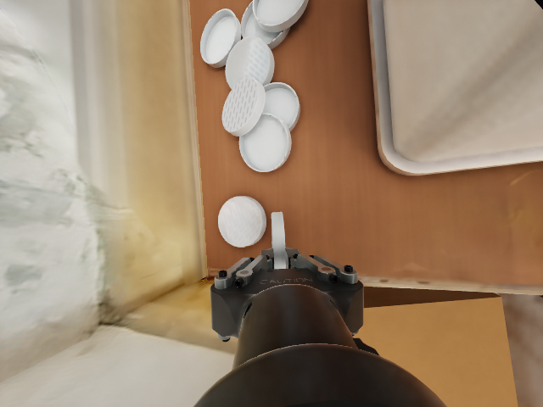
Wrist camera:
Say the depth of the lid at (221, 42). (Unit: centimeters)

34.4 cm

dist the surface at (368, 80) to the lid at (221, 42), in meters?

0.271 m

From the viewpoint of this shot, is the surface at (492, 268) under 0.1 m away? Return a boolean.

False

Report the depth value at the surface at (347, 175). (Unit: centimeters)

27.6 cm

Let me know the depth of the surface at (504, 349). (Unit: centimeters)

31.9 cm

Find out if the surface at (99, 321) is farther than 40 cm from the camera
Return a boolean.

False

